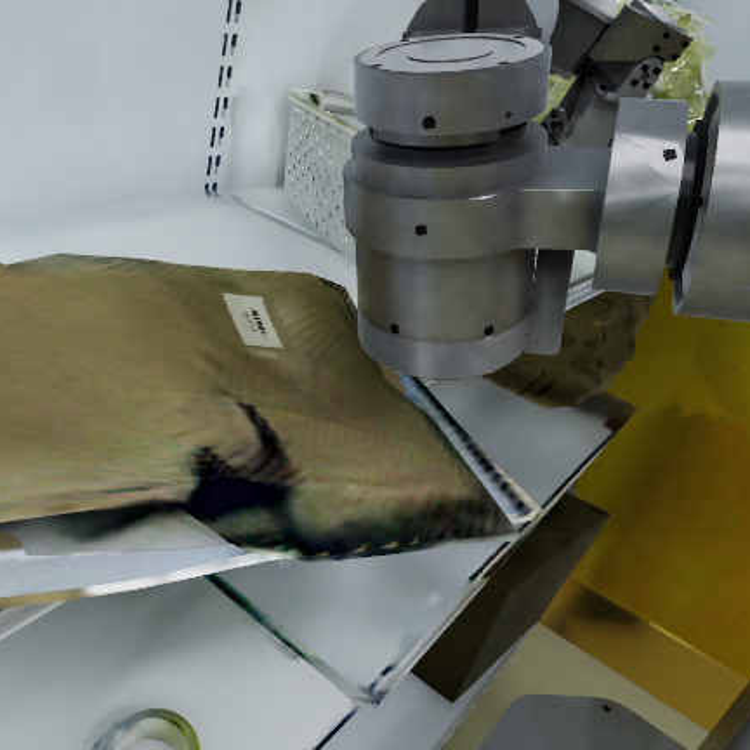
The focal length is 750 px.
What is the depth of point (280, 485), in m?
0.292
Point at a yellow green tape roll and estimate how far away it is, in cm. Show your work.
Pixel: (158, 724)
Opposite edges: (106, 729), (194, 729)
Size in the image = 194 - 106 = 88 px
Real size ≈ 7.5 cm
Depth = focal length * real size / size in the image = 750 * 7.5 / 88 = 63.9 cm
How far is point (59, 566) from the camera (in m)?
0.264
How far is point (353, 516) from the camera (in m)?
0.294
